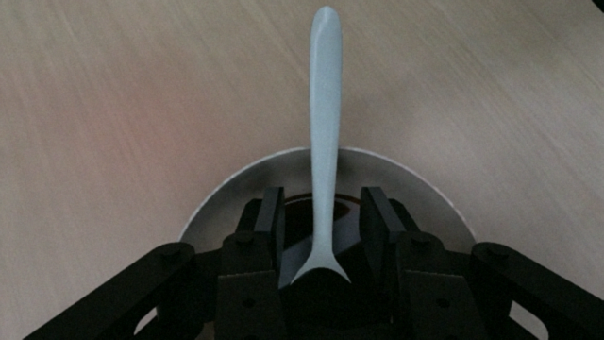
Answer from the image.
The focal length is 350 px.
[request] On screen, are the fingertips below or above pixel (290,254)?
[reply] above
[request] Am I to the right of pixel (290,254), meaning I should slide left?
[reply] yes
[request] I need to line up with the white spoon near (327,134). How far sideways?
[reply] 0.1 centimeters right
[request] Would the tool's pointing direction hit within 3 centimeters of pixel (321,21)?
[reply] no
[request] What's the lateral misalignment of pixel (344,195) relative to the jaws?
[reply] 1.2 centimeters right
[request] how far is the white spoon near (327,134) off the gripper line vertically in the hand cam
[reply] 3.1 centimeters up
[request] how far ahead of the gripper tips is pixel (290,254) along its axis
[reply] 1.5 centimeters
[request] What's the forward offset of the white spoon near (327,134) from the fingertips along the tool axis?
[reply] 0.6 centimeters
